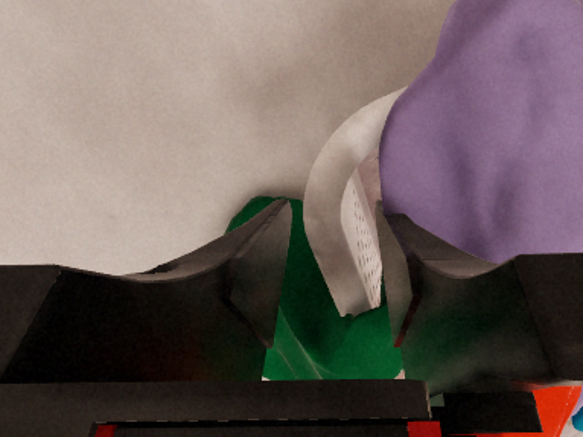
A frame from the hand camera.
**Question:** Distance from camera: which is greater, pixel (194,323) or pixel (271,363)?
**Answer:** pixel (271,363)

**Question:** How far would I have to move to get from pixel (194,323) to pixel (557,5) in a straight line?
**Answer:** about 12.9 cm

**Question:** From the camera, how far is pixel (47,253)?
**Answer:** about 21.8 cm

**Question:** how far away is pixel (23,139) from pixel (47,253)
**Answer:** about 6.6 cm

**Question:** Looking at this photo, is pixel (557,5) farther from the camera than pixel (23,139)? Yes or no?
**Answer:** no

